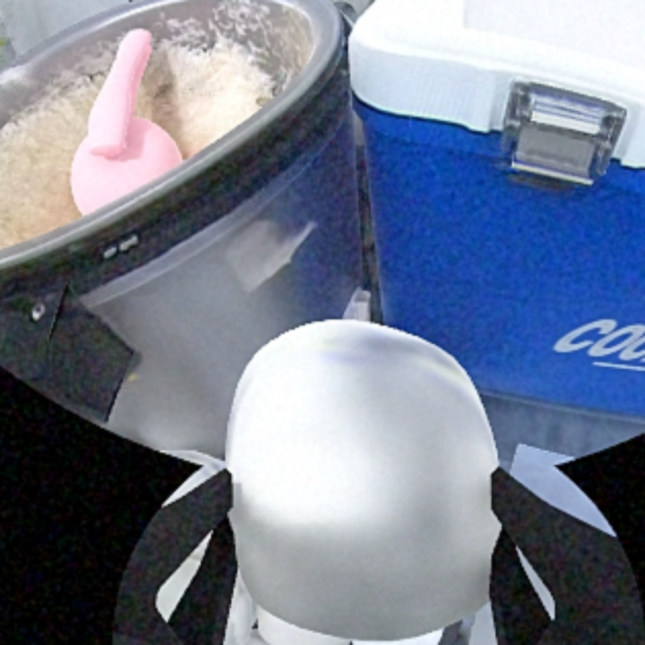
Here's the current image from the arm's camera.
The wrapped rice cake near (379, 422) sits 10.5 centimetres from the camera.
The estimated distance from the point at (107, 207) to the wrapped rice cake near (379, 422) is 13.7 centimetres.
Out of the point at (211, 3) and the point at (439, 476), the one further from the camera is the point at (211, 3).
The distance separating the point at (439, 476) and the point at (119, 265) is roughly 14.1 centimetres.
From the point at (211, 3) to the point at (334, 97) it is 25.4 centimetres.
Comparing the point at (392, 177) with the point at (107, 207), the object at greater depth is the point at (392, 177).
The point at (119, 265) and the point at (56, 138) differ in depth, and the closer of them is the point at (119, 265).
The point at (334, 97) has a depth from the camera of 20.1 centimetres.
